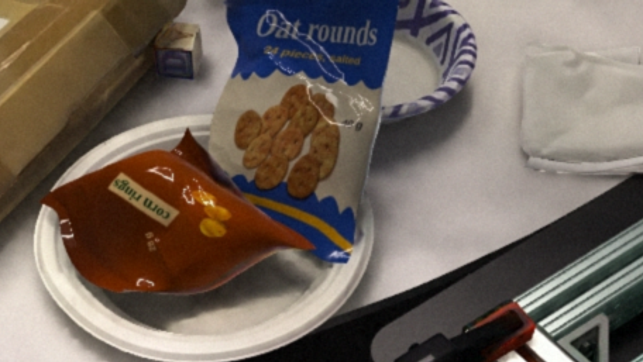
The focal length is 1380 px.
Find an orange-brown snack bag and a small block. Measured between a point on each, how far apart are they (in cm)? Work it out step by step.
Orange-brown snack bag: at (140, 223), depth ≈ 87.7 cm
Small block: at (182, 54), depth ≈ 102.5 cm
Difference across the image ≈ 13.4 cm
Depth difference = 102.5 - 87.7 = 14.8 cm
Distance = √(difference across the image² + depth difference²) = √(13.4² + 14.8²) = 20.0 cm
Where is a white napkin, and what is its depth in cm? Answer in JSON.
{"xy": [607, 97], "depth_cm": 100.2}
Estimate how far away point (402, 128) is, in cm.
100.3
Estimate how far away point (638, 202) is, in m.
0.948
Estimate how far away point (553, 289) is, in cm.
85.1
